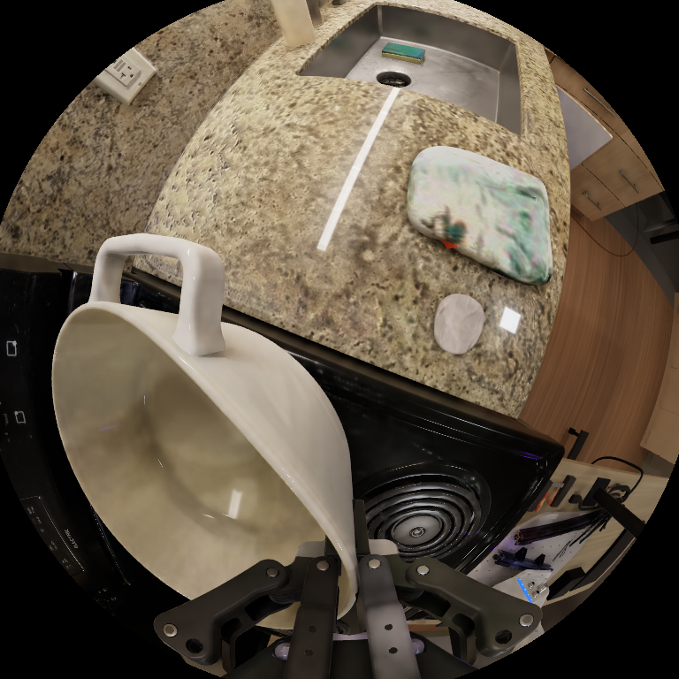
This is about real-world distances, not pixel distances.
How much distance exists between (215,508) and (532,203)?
496mm

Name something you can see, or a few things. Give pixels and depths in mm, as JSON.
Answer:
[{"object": "stove coil", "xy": [427, 527], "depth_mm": 202}, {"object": "cloth", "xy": [442, 178], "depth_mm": 217}, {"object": "white pot", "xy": [204, 473], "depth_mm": 191}, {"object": "cupboard drawer", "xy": [576, 193], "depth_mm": 710}]

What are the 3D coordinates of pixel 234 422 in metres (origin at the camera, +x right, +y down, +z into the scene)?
(-0.029, 0.023, 0.061)

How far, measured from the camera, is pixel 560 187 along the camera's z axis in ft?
0.68

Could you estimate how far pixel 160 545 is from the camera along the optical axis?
13.2 cm

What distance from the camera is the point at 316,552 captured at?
76 mm

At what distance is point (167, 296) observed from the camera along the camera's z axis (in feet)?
0.73

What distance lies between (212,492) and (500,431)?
29.2cm

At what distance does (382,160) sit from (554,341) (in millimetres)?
1382

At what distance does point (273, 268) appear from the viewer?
0.862 ft

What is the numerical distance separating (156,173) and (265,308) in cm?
30.4

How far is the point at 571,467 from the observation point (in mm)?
281

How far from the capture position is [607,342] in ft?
3.04

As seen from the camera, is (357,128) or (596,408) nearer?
(357,128)

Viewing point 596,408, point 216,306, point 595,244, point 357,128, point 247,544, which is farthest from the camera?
point 596,408

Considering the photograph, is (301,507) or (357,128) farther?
(357,128)

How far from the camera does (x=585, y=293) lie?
93.9cm

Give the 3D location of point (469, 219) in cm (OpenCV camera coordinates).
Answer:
(13.7, -12.7, 21.5)
